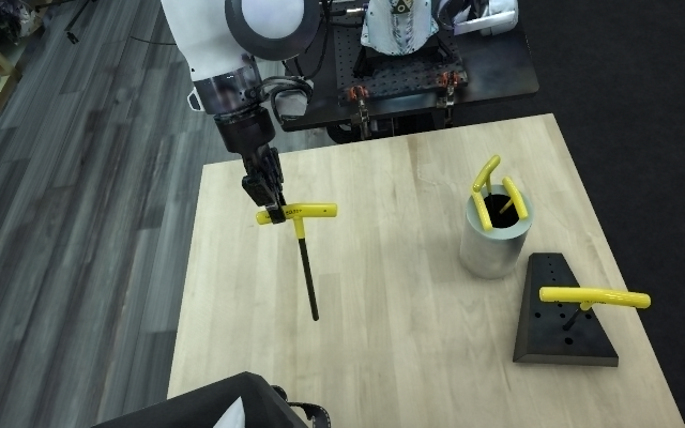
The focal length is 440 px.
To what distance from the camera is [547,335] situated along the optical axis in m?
0.684

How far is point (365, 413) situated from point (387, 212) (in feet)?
1.254

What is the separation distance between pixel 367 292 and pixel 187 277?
1.221 feet

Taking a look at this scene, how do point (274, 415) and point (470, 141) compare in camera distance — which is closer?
point (274, 415)

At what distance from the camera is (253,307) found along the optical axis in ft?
2.743

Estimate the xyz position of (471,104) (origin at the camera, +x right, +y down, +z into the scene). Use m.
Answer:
(0.292, -0.248, 0.990)

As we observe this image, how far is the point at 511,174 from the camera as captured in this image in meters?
0.898

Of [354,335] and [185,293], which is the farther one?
[185,293]

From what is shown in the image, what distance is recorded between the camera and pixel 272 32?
457 mm

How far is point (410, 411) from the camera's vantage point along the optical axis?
69.8 cm

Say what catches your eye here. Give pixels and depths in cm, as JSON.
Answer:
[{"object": "yellow handled hex key", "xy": [321, 212], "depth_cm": 66.8}]

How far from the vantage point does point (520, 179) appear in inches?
34.99

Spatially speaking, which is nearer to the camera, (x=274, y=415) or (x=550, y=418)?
(x=274, y=415)

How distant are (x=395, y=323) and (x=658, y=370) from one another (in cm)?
40.8

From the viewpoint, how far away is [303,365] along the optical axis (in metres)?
0.763

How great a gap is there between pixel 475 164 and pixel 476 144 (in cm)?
5.3

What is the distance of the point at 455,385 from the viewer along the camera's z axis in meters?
0.707

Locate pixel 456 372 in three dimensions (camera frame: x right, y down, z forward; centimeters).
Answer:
(18.7, 26.0, 71.6)
